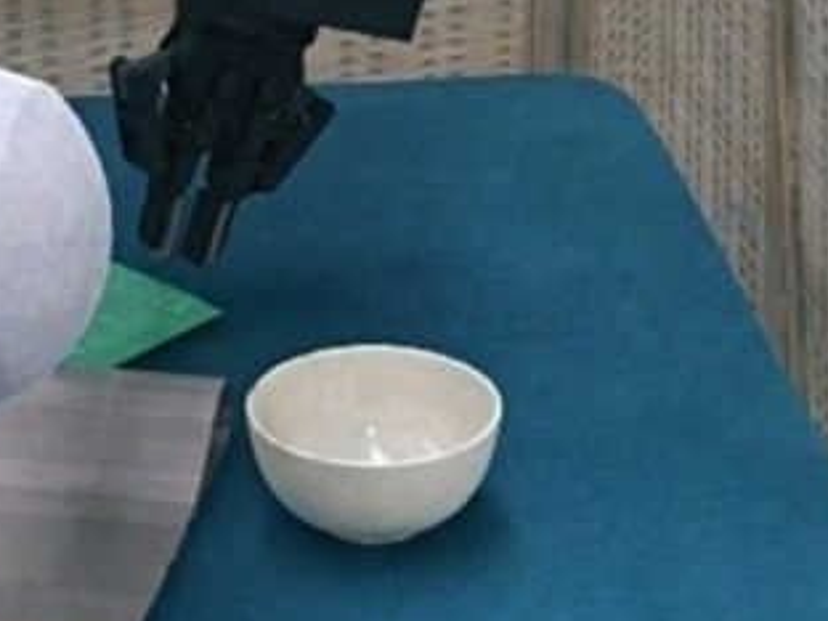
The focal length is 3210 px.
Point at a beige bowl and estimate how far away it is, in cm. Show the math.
Position in the image: (356, 455)
Endpoints: (252, 444), (496, 444)
Size in pixels = 496 - 252 = 244 px
Real size ~ 11.0 cm
Distance from the camera = focal length * real size / size in pixels = 3210 * 11.0 / 244 = 144.7 cm
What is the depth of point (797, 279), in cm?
197.3
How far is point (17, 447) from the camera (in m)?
1.524
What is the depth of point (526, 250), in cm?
175.4
